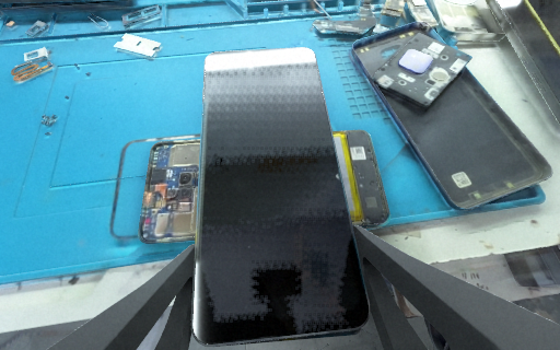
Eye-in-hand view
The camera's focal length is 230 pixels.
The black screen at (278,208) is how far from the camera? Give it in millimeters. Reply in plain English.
Looking through the camera, the black screen at (278,208) is about 113 millimetres away.
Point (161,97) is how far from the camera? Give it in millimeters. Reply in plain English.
Looking through the camera, point (161,97) is about 199 millimetres away.
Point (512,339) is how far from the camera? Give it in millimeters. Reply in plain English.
Looking through the camera, point (512,339) is about 44 millimetres away.
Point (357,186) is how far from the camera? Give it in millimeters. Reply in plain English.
Looking through the camera, point (357,186) is about 159 millimetres away.
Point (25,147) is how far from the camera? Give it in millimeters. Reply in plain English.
Looking through the camera, point (25,147) is about 180 millimetres away.
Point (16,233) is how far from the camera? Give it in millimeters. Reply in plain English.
Looking through the camera, point (16,233) is about 155 millimetres away.
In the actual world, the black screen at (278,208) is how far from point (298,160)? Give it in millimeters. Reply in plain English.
The black screen at (278,208) and point (298,160) sit about 29 millimetres from each other.
